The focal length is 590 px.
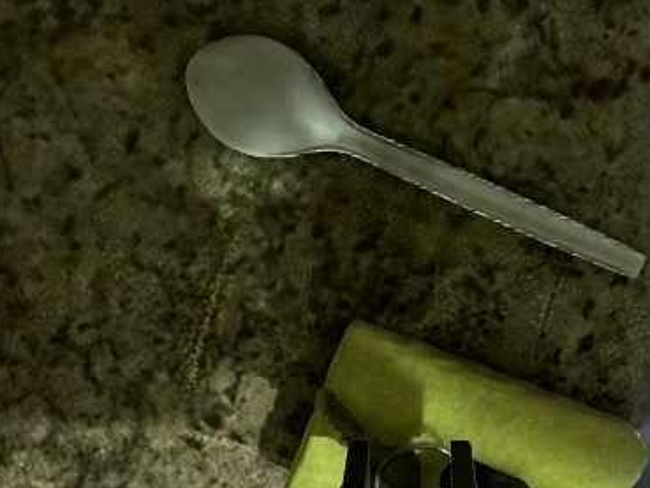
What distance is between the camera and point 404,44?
7.61 inches

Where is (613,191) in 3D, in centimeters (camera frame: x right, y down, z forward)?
(10.0, -1.8, 19.2)

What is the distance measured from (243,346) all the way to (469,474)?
9.9 centimetres

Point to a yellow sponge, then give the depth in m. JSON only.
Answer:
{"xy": [566, 469], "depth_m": 0.194}

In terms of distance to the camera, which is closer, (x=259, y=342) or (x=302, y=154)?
(x=302, y=154)

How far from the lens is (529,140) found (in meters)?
0.193

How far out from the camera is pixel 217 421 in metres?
0.232

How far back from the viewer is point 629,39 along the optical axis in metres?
0.182

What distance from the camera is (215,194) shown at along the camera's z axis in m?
0.214

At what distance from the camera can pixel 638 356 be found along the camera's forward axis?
0.203 m

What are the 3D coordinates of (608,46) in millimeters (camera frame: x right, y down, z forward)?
(93, -65, 183)

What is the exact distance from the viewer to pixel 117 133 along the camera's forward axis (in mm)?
214

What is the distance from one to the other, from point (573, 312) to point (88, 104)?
0.182 m

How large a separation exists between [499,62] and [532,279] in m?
0.076

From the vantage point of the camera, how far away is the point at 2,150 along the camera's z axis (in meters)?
0.221

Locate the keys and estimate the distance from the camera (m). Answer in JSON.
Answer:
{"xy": [384, 487], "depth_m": 0.198}

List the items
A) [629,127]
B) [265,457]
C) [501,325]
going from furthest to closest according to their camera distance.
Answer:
[265,457] > [501,325] > [629,127]

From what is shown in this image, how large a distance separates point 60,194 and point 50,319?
47 millimetres

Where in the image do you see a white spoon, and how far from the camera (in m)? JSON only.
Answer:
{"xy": [266, 99], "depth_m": 0.190}

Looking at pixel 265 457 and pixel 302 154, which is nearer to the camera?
pixel 302 154
